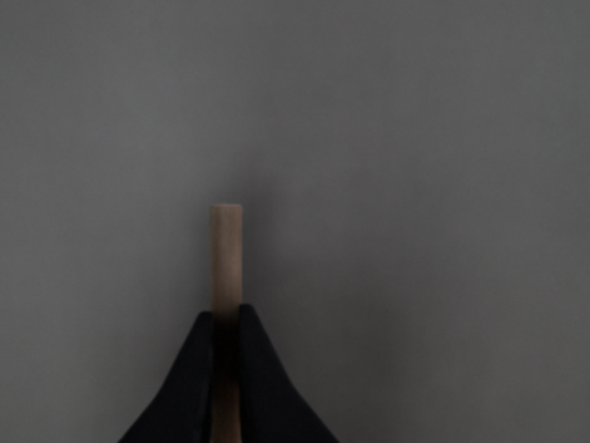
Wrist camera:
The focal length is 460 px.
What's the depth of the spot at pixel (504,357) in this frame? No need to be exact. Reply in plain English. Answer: 16 cm, roughly.
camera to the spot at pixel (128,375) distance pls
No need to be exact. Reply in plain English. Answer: I'd say 15 cm.
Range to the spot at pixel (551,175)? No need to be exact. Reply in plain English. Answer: Its depth is about 16 cm.
